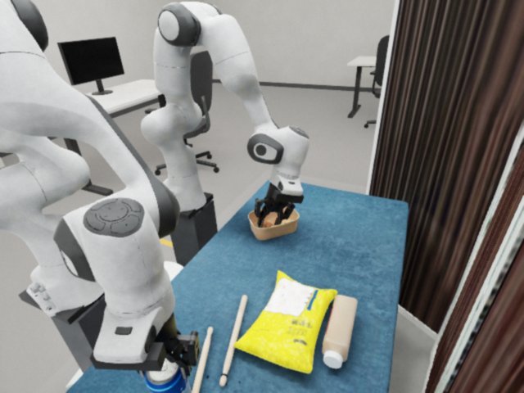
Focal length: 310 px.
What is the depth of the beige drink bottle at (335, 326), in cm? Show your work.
Actual size ~ 5.3 cm
Edge pixels: (327, 325), (351, 330)
Size in pixels = sqrt((351 - 327)**2 + (330 - 325)**2) = 25 px
Depth = focal length * actual size / size in pixels = 310 * 5.3 / 25 = 65.7 cm
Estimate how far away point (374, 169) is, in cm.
138.6
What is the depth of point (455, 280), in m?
1.21
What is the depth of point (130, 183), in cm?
50.3
